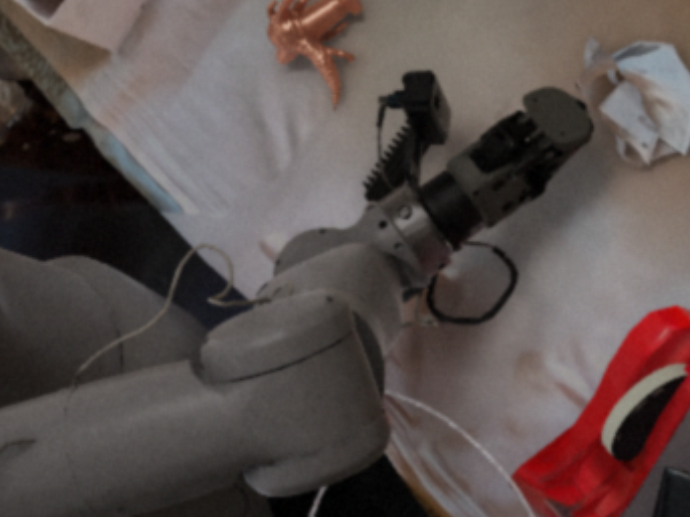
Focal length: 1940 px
Question: Estimate the distance that separates the spot at (606,59) and the crumpled white sheet at (658,79). Give it in m.
Answer: Roughly 0.05 m.

Question: What's the distance from my viewpoint to the crumpled white sheet at (658,79) in m?
Answer: Estimated at 1.57 m.

Question: The spot at (238,383) — depth in m?
Answer: Roughly 1.22 m from the viewpoint.

Question: Estimate depth: the spot at (260,475). Give it in m.
Answer: It's 1.23 m away.

